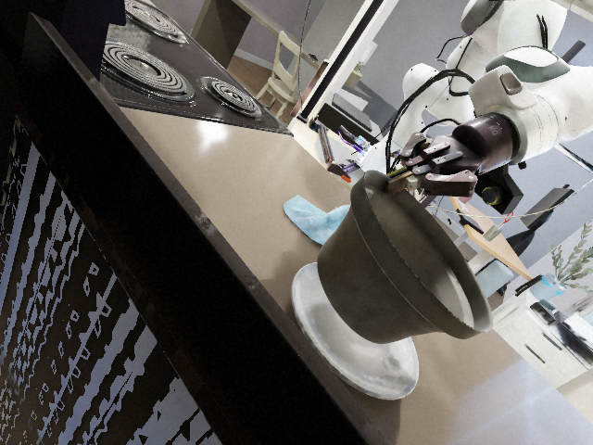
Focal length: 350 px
> How far is the spot at x=38, y=249 located from the grey round container at x=373, y=287, in cm? Tell me briefly.
Somewhere around 46.9 centimetres.
> Work out how far the spot at x=249, y=252 is from the camera's viewpoint. Use cm. Tell me briefly.
I'd estimate 48.6 centimetres.
> Distance between the spot at x=410, y=127 and the spot at x=123, y=278 please
Use cm. Tell me briefly.
roughly 102.7 centimetres
